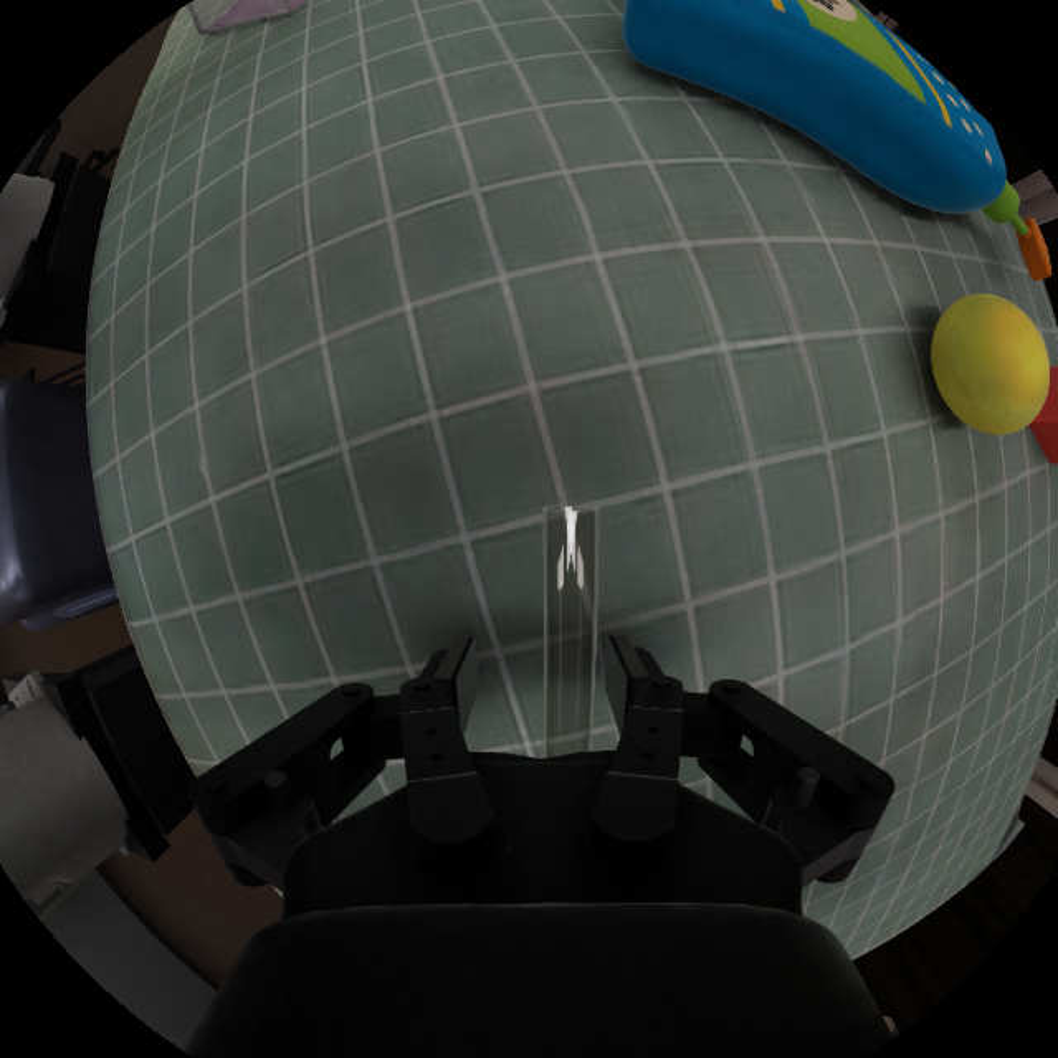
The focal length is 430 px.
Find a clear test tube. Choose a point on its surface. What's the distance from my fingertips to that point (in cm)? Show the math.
Where the fingertips would meet: at (541, 666), depth ≈ 14.8 cm
Clear test tube: at (561, 653), depth ≈ 14.4 cm
Ahead = object depth - fingertip depth = 14.4 - 14.8 = -0.4 cm
Right of the fingertips ≈ 0.7 cm
Down from the fingertips ≈ -0.6 cm
Distance = √(ahead² + right² + down²) = √((-0.4)² + 0.7² + (-0.6)²) = 1.0 cm
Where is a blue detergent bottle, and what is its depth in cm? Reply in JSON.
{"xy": [695, 71], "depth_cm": 10.9}
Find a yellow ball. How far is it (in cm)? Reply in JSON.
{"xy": [976, 343], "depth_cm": 9.5}
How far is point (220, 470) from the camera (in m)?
0.161
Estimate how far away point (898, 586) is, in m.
0.154
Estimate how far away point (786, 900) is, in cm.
3.6
